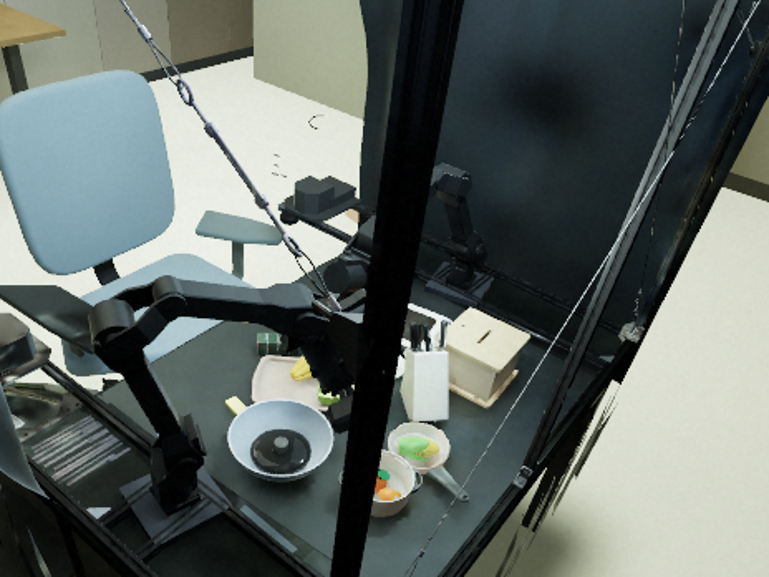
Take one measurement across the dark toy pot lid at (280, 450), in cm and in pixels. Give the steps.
Actual size: about 11.2 cm
Endpoints: (250, 450), (311, 450)
Size in pixels = 311 - 250 = 61 px
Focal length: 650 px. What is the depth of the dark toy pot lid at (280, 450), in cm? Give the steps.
Depth = focal length * actual size / size in pixels = 650 * 11.2 / 61 = 119.3 cm
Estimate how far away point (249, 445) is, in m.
1.222
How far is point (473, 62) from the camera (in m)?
1.521
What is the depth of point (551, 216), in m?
1.606
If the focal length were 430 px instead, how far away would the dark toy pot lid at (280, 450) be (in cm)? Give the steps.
Depth = focal length * actual size / size in pixels = 430 * 11.2 / 61 = 79.0 cm
